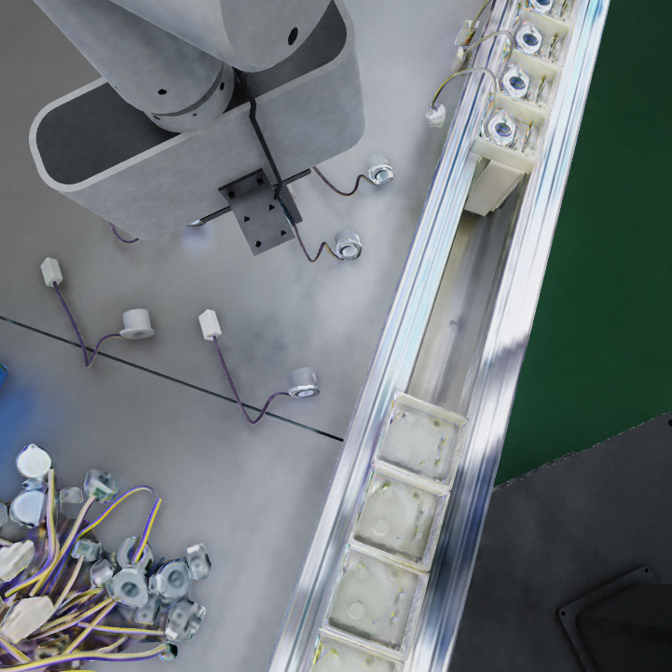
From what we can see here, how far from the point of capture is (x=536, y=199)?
48.8cm

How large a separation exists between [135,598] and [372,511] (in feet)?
0.632

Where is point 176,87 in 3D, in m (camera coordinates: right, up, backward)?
(-0.064, 0.100, -0.243)

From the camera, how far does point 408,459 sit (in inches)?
15.89

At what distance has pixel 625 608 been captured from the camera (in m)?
0.871

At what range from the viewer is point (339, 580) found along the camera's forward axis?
0.374 metres

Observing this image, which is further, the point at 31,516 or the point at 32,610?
the point at 31,516

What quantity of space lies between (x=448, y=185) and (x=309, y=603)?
324mm

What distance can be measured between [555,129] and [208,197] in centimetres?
32.3

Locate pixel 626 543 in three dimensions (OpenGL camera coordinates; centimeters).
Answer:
(47.8, -34.2, -100.0)

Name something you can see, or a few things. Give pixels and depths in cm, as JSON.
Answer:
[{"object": "square plastic tray", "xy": [403, 533], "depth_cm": 38.7}, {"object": "round flanged component", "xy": [516, 87], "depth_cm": 51.1}]

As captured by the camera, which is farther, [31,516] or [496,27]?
[496,27]

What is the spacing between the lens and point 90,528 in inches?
18.78

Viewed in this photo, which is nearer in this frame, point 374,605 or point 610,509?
point 374,605

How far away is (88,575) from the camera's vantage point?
464 millimetres

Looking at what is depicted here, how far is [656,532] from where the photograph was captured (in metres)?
1.011

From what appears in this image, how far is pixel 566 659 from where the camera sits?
0.930 meters

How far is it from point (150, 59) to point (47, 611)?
37.2 cm
